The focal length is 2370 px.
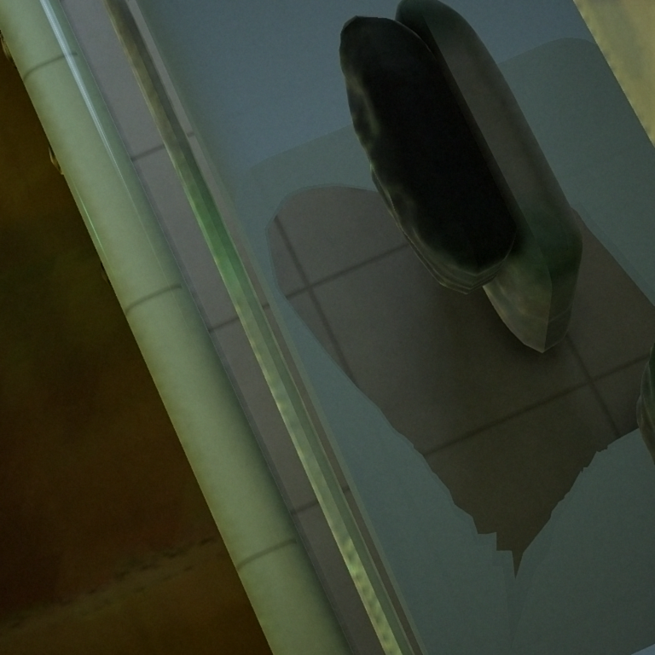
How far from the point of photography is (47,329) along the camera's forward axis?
7.198 feet

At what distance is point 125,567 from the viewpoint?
82.79 inches

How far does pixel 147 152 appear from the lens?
126.6 centimetres

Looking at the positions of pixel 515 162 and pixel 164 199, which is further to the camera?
pixel 164 199

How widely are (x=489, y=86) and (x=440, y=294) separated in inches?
6.04

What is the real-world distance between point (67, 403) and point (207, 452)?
994 millimetres

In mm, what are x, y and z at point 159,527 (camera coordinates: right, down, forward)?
(-150, 179, 2114)

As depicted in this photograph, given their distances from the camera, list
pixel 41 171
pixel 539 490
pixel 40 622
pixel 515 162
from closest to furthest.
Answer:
pixel 515 162 → pixel 539 490 → pixel 40 622 → pixel 41 171

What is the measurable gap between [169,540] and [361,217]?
0.92 m

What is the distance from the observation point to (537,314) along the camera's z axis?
112.3cm

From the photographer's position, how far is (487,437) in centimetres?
119.1

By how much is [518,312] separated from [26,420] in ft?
3.57

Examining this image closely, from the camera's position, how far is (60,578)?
2.10 meters

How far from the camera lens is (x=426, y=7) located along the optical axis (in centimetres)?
111.1

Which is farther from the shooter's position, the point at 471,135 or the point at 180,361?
the point at 180,361

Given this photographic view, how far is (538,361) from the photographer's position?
120.4 cm

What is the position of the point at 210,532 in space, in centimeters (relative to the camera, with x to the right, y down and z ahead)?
(-10.5, 18.3, 210.8)

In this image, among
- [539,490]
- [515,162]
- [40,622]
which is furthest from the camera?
[40,622]

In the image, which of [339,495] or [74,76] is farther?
[74,76]

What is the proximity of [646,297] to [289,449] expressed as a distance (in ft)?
0.65

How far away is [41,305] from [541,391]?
1.07 metres

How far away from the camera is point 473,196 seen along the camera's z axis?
106.2cm

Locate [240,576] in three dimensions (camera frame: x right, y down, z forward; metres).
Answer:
(-0.043, 0.123, 1.169)
